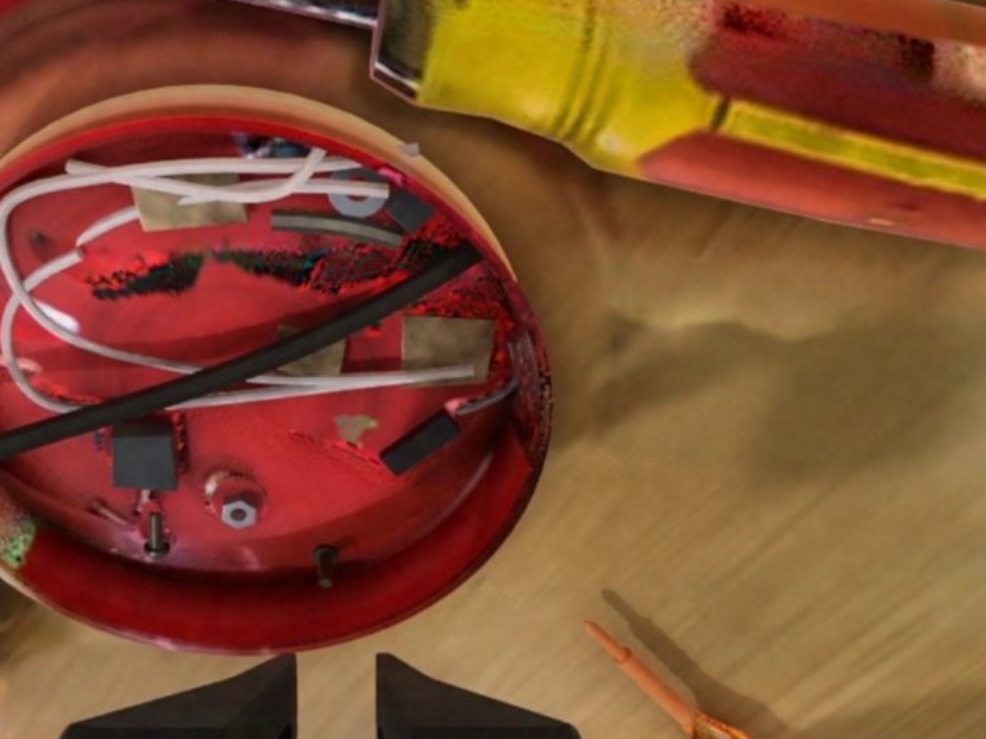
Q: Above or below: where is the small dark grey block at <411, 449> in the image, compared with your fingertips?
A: above
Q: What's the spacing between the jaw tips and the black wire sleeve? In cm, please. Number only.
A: 6.6
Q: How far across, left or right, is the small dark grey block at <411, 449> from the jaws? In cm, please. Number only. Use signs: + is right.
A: +1.4
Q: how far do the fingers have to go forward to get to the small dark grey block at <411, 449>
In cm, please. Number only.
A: 2.7
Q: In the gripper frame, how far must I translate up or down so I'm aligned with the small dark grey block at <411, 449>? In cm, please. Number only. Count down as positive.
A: -3.7
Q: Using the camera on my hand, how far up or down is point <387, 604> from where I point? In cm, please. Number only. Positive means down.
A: -0.3
